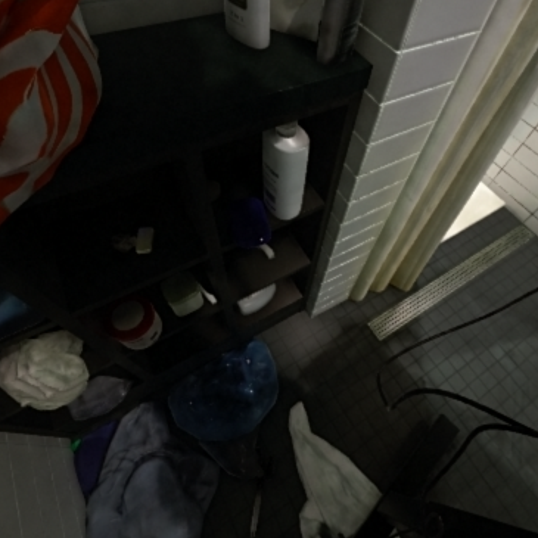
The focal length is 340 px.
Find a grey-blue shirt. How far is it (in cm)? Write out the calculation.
Pixel: (136, 503)
Edges: (88, 502), (203, 520)
Span in the image = √((203 - 88)² + (520 - 502)²) = 116 px
True span ≈ 28.9 cm
Depth = focal length · true span / span in the image = 340 · 28.9 / 116 = 84.7 cm
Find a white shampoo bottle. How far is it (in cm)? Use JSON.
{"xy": [245, 11], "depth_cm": 42.3}
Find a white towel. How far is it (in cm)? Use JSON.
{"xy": [351, 497], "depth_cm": 93.1}
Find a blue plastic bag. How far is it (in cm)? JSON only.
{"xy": [248, 385], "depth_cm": 97.7}
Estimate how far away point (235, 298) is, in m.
0.835
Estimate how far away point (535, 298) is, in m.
1.333
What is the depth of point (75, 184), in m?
0.369
